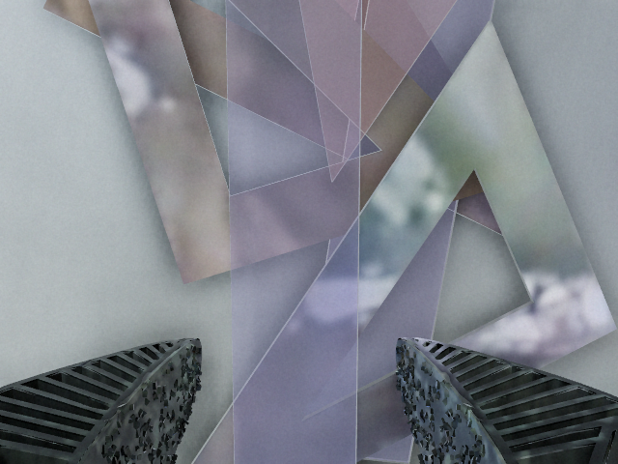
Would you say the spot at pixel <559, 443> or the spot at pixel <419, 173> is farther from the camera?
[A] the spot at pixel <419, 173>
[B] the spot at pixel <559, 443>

A

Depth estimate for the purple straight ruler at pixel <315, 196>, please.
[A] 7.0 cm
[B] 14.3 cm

B

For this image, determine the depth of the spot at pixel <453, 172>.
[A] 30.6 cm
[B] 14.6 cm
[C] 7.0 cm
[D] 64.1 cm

B

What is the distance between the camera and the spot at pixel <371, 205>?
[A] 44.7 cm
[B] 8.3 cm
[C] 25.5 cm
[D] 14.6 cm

D

